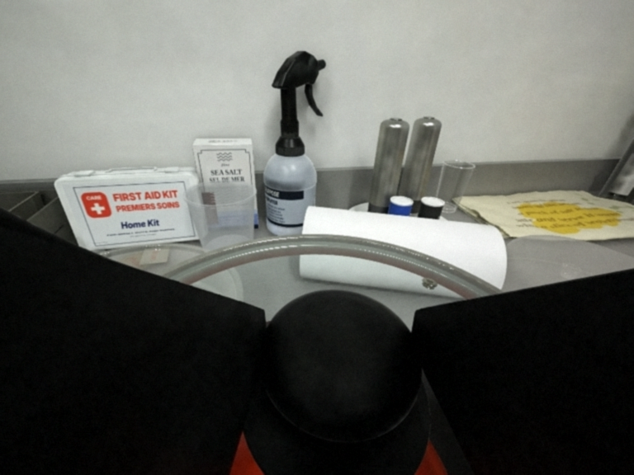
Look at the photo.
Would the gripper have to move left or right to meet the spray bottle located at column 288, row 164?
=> left
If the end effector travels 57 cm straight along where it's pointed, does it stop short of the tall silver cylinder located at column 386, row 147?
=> No
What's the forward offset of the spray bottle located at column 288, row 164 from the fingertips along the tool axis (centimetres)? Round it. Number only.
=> 42
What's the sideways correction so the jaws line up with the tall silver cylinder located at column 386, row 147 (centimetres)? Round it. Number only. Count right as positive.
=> 12
